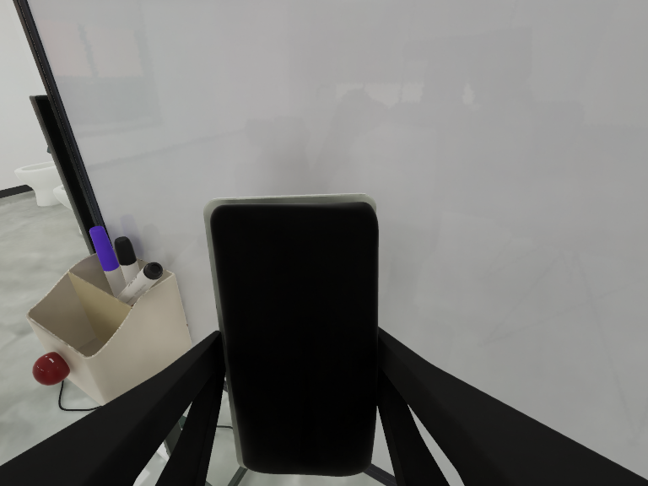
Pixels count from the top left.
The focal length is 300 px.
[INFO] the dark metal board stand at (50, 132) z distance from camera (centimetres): 27.4
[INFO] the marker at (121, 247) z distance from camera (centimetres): 28.6
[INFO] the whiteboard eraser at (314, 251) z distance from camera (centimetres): 8.1
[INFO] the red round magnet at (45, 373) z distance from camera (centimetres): 24.4
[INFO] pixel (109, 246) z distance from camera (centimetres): 31.2
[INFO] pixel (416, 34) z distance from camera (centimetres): 13.6
